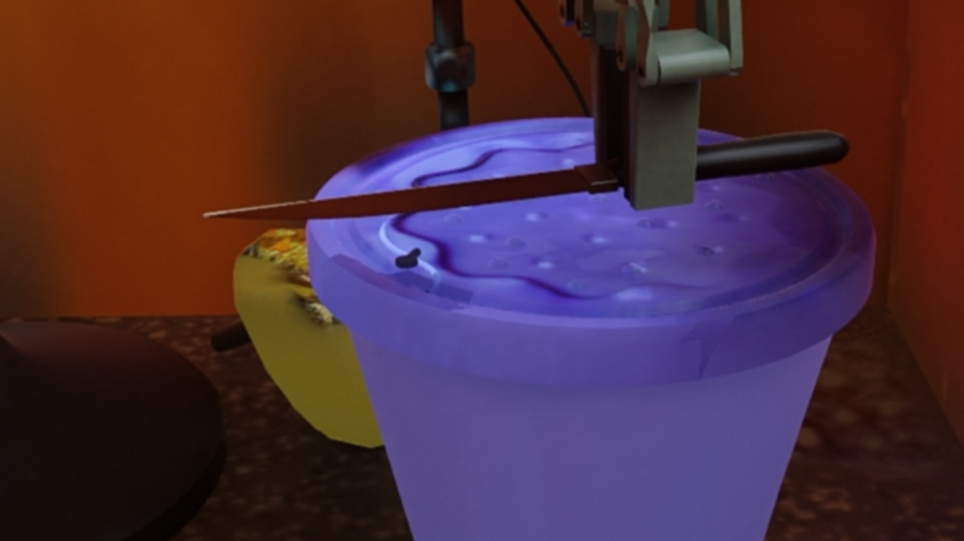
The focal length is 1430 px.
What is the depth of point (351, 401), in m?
0.804
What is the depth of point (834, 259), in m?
0.541
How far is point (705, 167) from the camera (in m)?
0.513
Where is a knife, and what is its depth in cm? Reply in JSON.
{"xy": [534, 184], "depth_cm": 50.5}
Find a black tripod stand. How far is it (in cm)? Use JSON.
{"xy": [454, 69], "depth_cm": 78.0}
